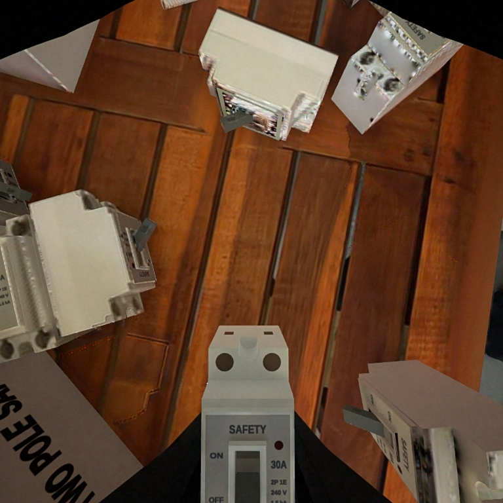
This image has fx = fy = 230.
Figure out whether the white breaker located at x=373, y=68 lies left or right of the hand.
Right
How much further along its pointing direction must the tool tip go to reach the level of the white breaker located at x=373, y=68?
5.2 centimetres
